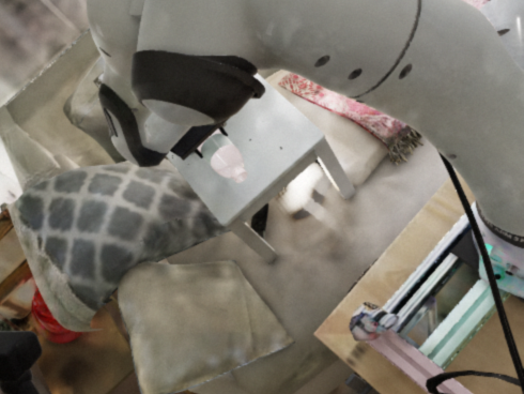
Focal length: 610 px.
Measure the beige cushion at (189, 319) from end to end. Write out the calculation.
Physical size ≈ 31.1 cm
Endpoints: (128, 335), (262, 301)
Size in pixels = √((262 - 128)² + (335 - 301)²) = 138 px
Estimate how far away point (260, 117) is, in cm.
126.0
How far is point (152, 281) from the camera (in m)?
1.31
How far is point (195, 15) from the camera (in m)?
0.50
